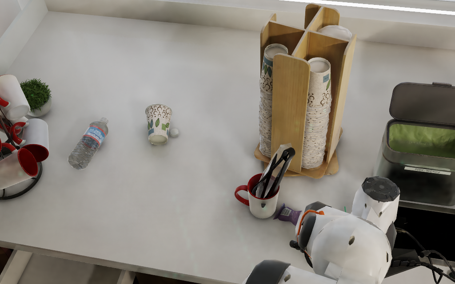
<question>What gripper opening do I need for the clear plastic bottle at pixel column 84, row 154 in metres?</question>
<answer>0.06 m</answer>
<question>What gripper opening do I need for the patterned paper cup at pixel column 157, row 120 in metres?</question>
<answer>0.07 m</answer>
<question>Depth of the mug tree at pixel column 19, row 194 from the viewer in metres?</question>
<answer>1.63 m</answer>
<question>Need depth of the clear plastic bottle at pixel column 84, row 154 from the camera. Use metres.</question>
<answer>1.66 m</answer>
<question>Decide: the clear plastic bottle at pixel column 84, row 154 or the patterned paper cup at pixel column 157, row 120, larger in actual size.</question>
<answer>The clear plastic bottle</answer>
